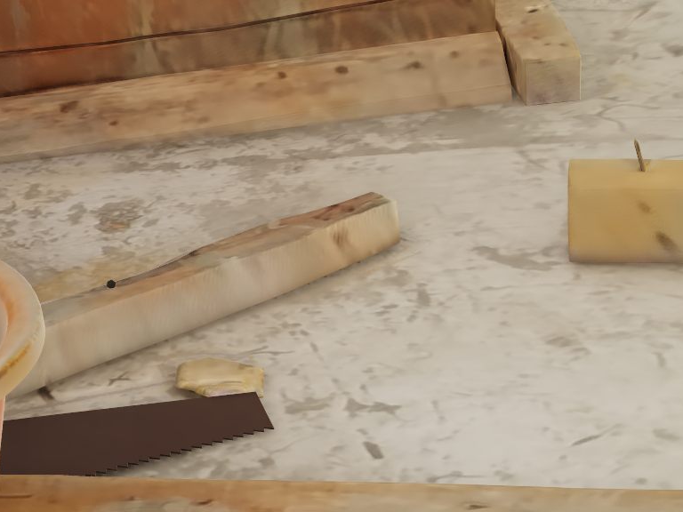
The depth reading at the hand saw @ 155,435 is 140 cm.
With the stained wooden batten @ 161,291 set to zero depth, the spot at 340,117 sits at 34 cm.
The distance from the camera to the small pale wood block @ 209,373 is 145 cm.
